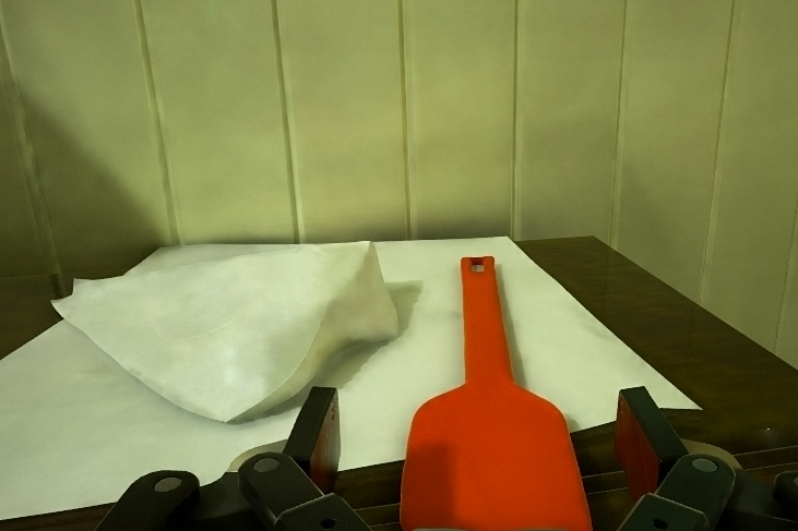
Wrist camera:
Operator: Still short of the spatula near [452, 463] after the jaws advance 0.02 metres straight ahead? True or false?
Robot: False.
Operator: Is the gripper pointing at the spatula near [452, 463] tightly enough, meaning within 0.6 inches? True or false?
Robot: False.
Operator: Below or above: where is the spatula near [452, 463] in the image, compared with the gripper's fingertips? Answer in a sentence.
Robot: In the image, the spatula near [452, 463] is below the gripper's fingertips.
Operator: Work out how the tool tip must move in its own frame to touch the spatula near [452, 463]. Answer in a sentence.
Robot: The hand-frame displacement from the fingertips to the spatula near [452, 463] is 0.3 inches to the left, 1.0 inches down and 0.3 inches forward.
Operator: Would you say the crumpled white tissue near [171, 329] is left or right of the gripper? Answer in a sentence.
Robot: To bring the tool in line with the crumpled white tissue near [171, 329], nudge it left.
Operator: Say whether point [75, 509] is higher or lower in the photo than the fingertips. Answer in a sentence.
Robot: In the photo, point [75, 509] appears lower than the fingertips.
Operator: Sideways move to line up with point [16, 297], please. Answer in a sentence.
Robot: Taken left-right from the claw, point [16, 297] is located 10.5 inches to the left.
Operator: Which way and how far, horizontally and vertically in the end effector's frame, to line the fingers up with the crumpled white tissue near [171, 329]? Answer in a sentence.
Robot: In the gripper's own frame, pointing the fingers straight at the crumpled white tissue near [171, 329] calls for a shift of 5.5 inches to the left and 0.7 inches down.
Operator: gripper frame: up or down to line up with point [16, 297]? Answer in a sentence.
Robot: In the gripper frame, the vertical direction toward point [16, 297] is down.
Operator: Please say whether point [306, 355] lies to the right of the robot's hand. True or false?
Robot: False.
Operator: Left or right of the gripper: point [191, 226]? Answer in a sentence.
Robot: Relative to the end effector, point [191, 226] falls on the left.
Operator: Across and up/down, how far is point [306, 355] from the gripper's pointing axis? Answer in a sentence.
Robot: To center point [306, 355] on the tool axis, the gripper moves 2.6 inches to the left and 0.5 inches down.
